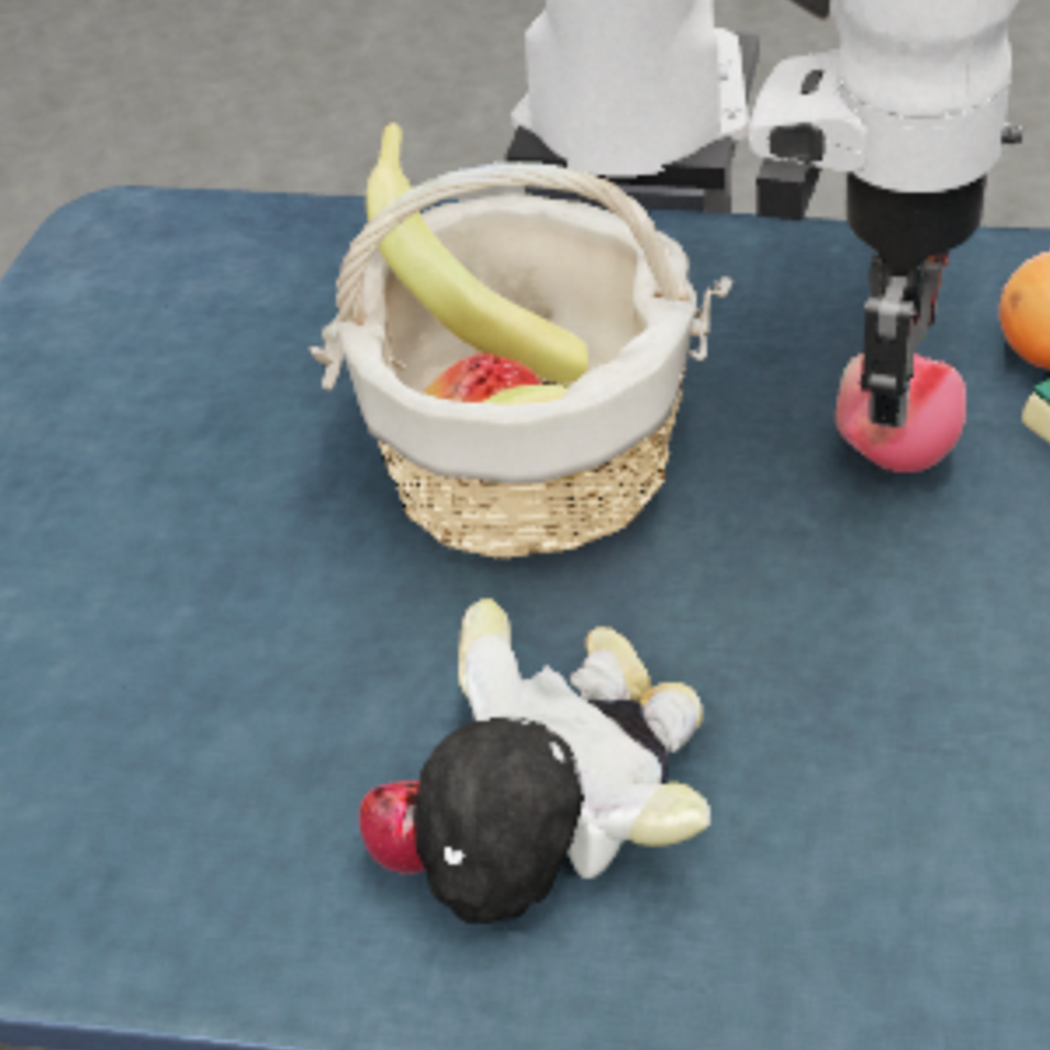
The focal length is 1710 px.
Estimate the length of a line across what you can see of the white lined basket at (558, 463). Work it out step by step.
Real size ≈ 24.0 cm
Edge pixels: (444, 543), (571, 168)
Size in pixels = √((571 − 444)² + (543 − 168)²) = 396 px
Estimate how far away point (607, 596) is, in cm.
101.0
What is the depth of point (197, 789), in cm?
92.8
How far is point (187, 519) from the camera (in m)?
1.077
